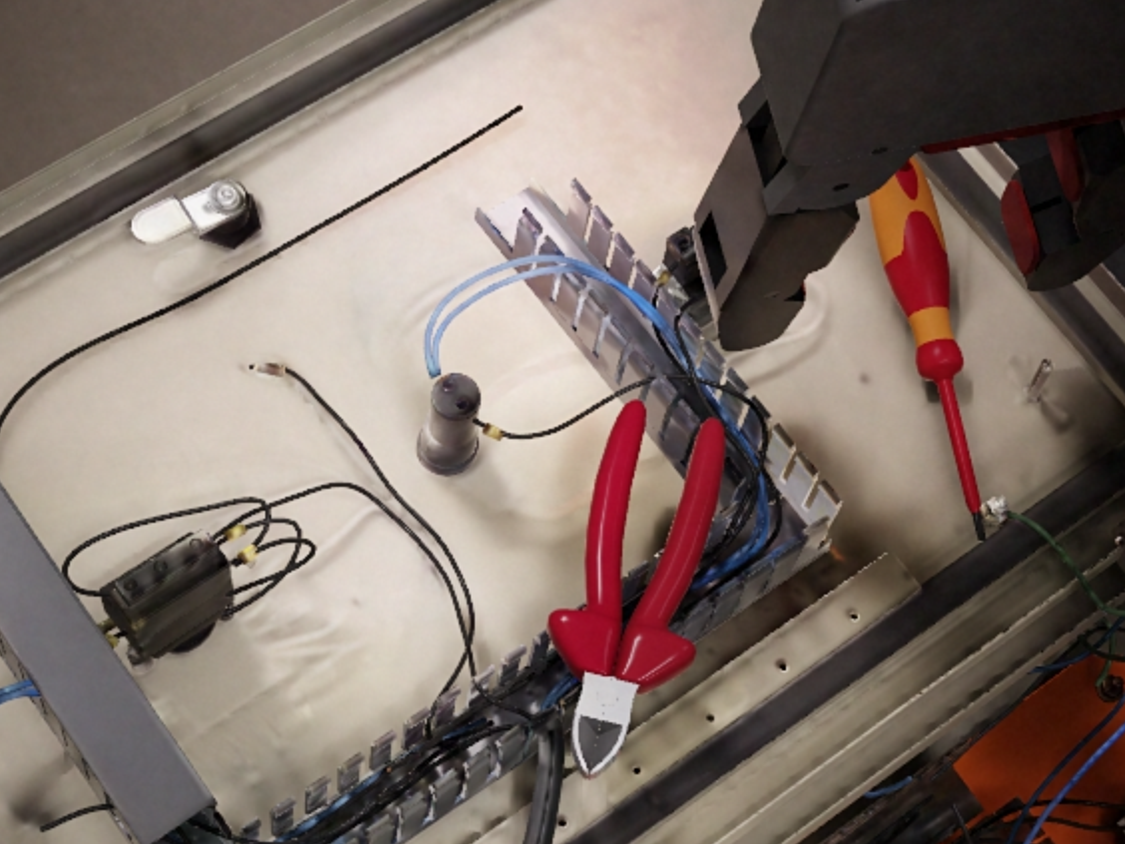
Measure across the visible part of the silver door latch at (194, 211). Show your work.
Actual size ≈ 5.2 cm
Opposite edges: (131, 230), (249, 196)
Size in the image = sqrt((249 - 131)^2 + (230 - 196)^2) = 123 px
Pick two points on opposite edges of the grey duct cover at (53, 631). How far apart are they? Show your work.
Actual size ≈ 3.1 cm
Opposite edges: (15, 658), (86, 610)
Size in the image = sqrt((86 - 15)^2 + (658 - 610)^2) = 86 px
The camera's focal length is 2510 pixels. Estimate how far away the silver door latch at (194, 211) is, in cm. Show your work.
Distance = focal length * actual size / size in the image = 2510 * 5.2 / 123 = 106.1 cm
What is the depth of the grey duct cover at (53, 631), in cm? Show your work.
Distance = focal length * actual size / size in the image = 2510 * 3.1 / 86 = 90.5 cm
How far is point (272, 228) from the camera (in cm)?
106.4
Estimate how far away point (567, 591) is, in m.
1.02
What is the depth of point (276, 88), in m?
1.08
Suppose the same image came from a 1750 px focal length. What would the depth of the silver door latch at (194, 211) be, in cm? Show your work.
Distance = focal length * actual size / size in the image = 1750 * 5.2 / 123 = 74.0 cm
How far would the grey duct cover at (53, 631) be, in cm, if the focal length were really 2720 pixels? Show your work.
Distance = focal length * actual size / size in the image = 2720 * 3.1 / 86 = 98.0 cm
